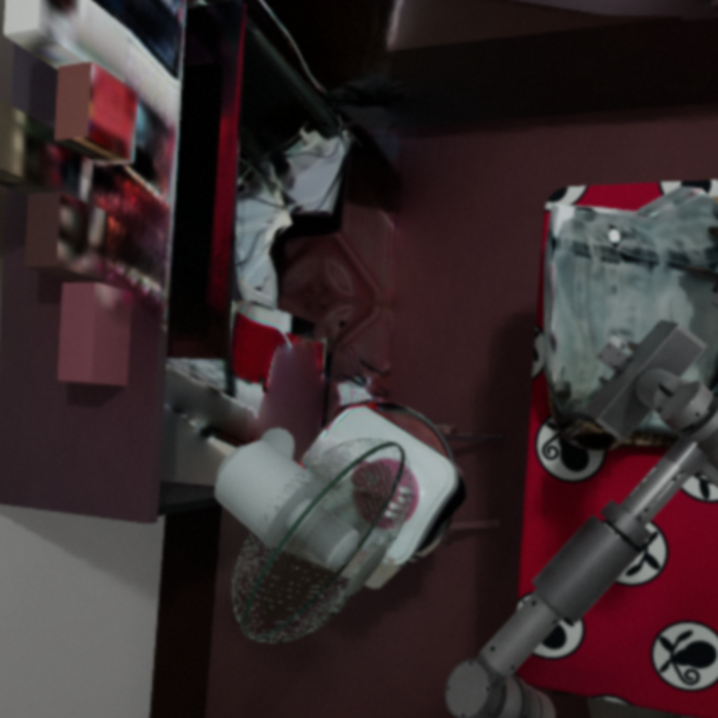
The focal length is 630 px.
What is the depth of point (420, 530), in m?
1.215
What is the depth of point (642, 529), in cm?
61.2
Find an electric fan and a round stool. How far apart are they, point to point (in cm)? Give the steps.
Electric fan: pixel (325, 525), depth ≈ 83.5 cm
Round stool: pixel (424, 429), depth ≈ 124.3 cm
Offset across the image ≈ 18.6 cm
Depth offset = 124.3 - 83.5 = 40.8 cm
Distance = √(offset across the image² + depth offset²) = √(18.6² + 40.8²) = 44.8 cm
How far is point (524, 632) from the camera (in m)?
0.630
